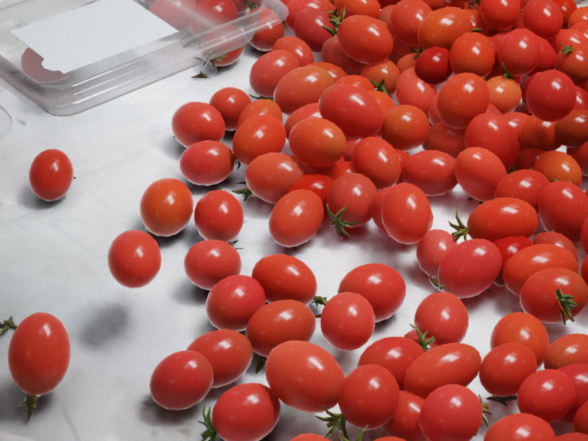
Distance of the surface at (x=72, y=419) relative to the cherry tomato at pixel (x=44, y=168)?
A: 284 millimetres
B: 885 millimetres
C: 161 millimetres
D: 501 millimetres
C

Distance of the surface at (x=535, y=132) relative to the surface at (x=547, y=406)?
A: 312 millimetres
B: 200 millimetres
B

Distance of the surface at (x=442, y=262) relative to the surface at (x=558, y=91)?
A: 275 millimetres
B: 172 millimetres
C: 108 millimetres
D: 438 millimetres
C

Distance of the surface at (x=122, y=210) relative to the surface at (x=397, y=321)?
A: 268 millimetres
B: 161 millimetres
B

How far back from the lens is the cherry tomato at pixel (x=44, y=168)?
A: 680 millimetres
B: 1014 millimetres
A

